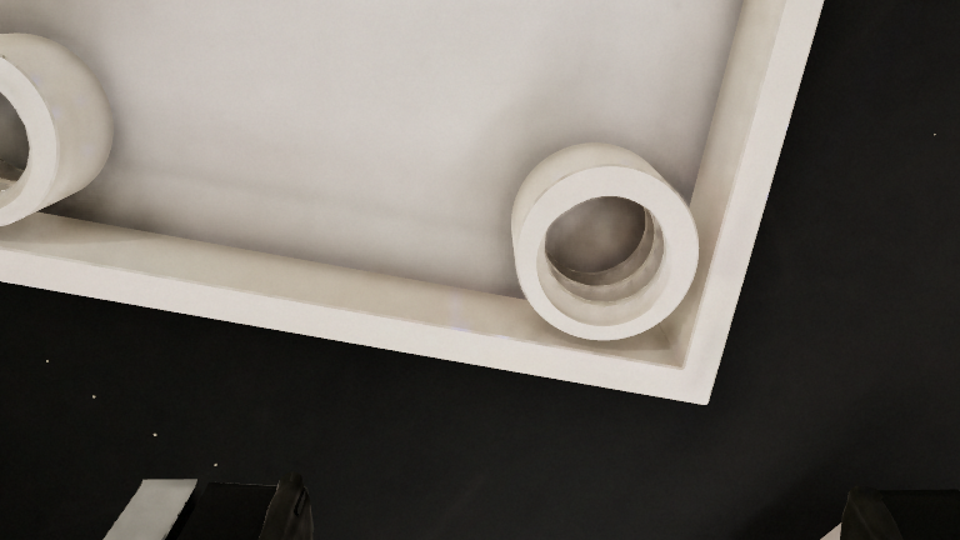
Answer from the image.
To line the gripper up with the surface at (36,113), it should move 0.086 meters left and 0.027 meters up.
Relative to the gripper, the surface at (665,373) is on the right.
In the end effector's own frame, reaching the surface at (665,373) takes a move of 0.023 meters right, 0.021 meters down and 0.080 meters forward.
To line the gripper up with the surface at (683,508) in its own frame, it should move 0.035 meters right and 0.069 meters down.
